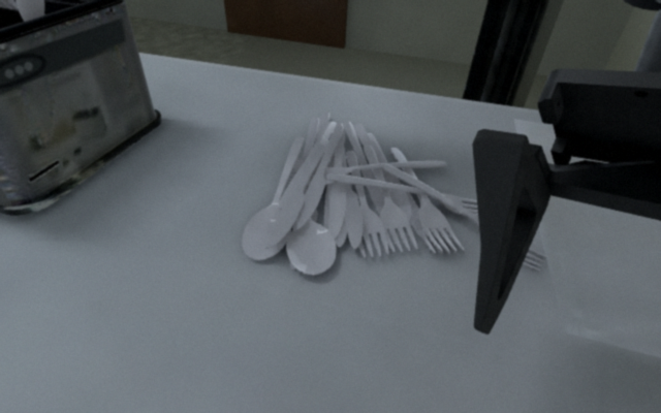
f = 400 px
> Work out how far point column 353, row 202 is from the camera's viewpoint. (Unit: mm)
338
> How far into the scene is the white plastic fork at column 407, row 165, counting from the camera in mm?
370
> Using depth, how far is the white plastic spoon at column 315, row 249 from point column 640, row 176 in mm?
201
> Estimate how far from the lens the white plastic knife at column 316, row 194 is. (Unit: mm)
339
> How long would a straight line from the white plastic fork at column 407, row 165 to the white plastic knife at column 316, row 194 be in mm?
92
